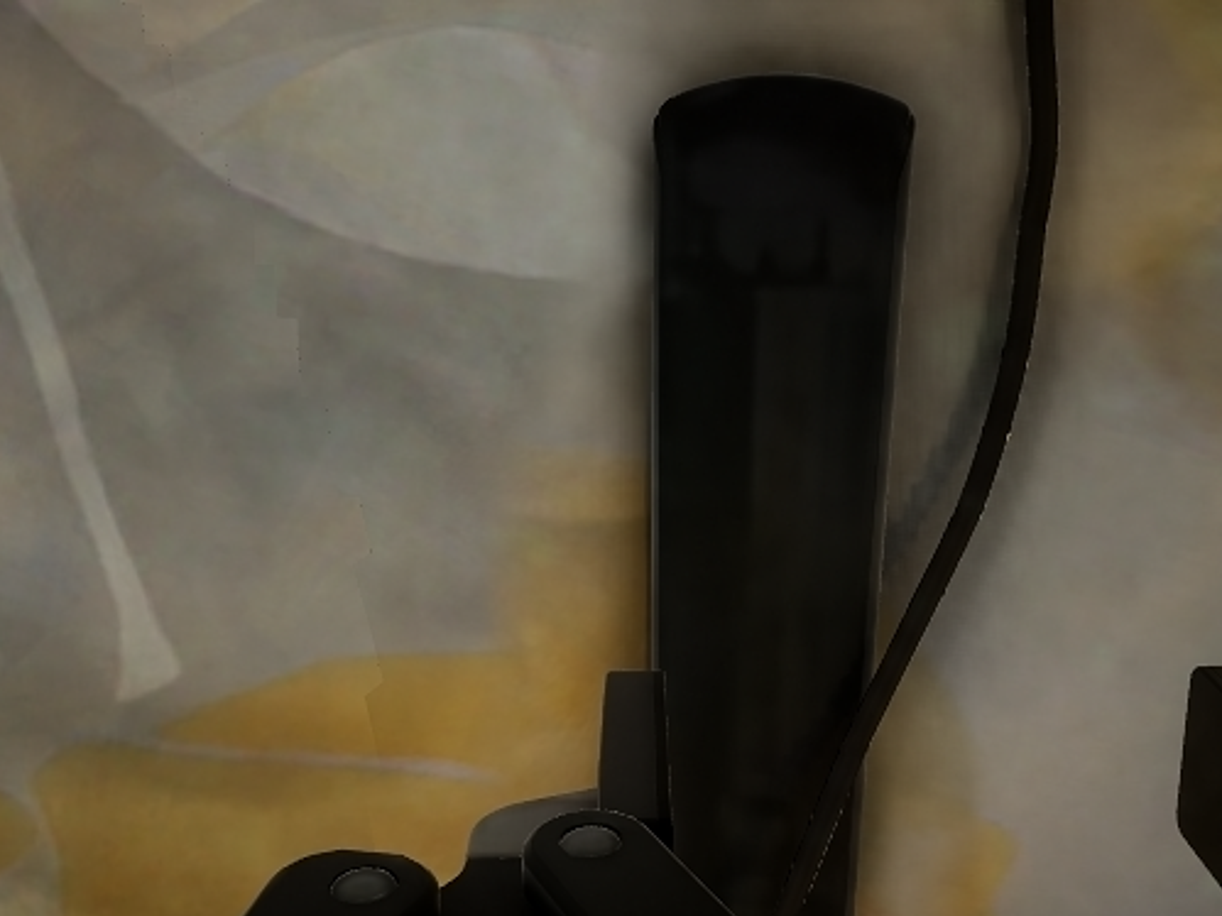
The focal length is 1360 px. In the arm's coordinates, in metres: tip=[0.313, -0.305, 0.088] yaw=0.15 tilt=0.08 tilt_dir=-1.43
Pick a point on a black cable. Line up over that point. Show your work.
Black cable: at (1039, 170)
Going straight down, the gripper lands at: (803, 450)
Offset right in the picture: about 0.045 m
Offset up in the picture: about 0.053 m
Picture right, in the arm's axes = (cos(yaw), sin(yaw)) = (cos(0.15), sin(0.15)) = (0.989, 0.149)
Picture up, in the arm's axes = (-sin(yaw), cos(yaw)) = (-0.149, 0.989)
Move = offset right * picture right + offset up * picture up = 0.045 * (0.989, 0.149) + 0.053 * (-0.149, 0.989) = (0.037, 0.059) m
Goal = tip + move = (0.313, -0.305) + (0.037, 0.059) = (0.350, -0.246) m
Distance to move = sqrt(0.037^2 + 0.059^2) = 0.070 m
Already lined up (within 0.02 m)? 0.070 >= 0.02, so no
